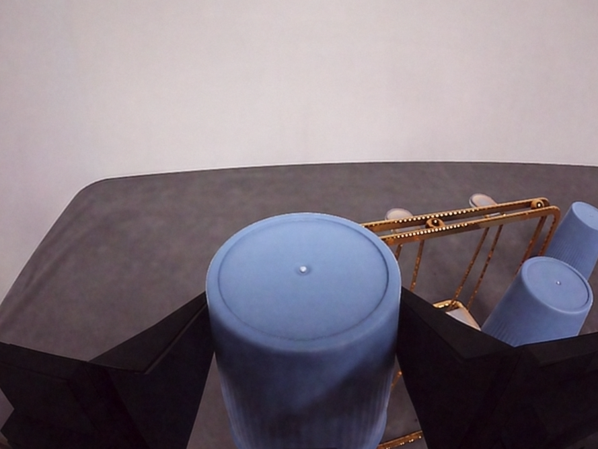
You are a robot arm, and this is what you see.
<question>How far away from the viewer does the gold cup rack at (401, 224) sit?</question>
<answer>18.0 centimeters</answer>
<question>How far away from the viewer does the blue cup at (319, 279) sit?</question>
<answer>9.3 centimeters</answer>
<question>How far away from the viewer does the surface at (455, 35) sit?</question>
<answer>47.2 centimeters</answer>
<question>How far away from the viewer does the surface at (272, 246) sit?</question>
<answer>10.6 centimeters</answer>
<question>How far away from the viewer does the surface at (296, 309) sit?</question>
<answer>8.5 centimeters</answer>
<question>How far away from the viewer does the surface at (6, 237) sit?</question>
<answer>67.2 centimeters</answer>
